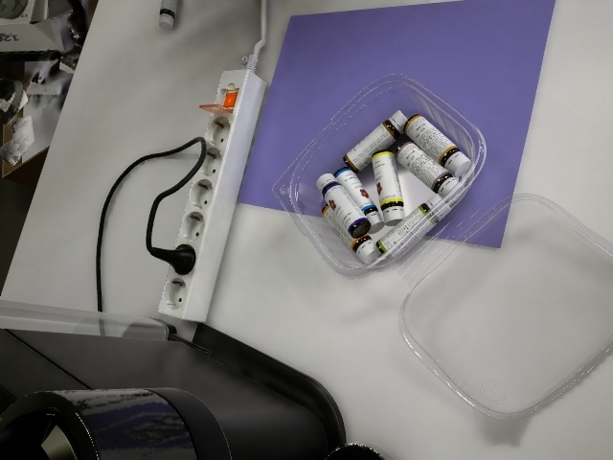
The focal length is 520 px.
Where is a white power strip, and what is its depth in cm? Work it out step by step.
Position in the image: (192, 289)
Endpoints: (192, 180), (238, 192)
Apparent span = sqrt((238 - 192)^2 + (192 - 180)^2) = 48 px
True span ≈ 5.9 cm
Depth = focal length * true span / apparent span = 520 * 5.9 / 48 = 63.9 cm
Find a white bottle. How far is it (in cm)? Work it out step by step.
Position in the image: (412, 127)
Endpoints: (422, 148), (438, 130)
Apparent span = sqrt((438 - 422)^2 + (148 - 130)^2) = 24 px
True span ≈ 2.3 cm
Depth = focal length * true span / apparent span = 520 * 2.3 / 24 = 49.8 cm
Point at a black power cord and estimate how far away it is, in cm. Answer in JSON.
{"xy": [170, 193], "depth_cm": 56.0}
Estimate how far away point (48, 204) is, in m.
0.896
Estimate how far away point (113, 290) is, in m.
0.753
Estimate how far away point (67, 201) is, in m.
0.868
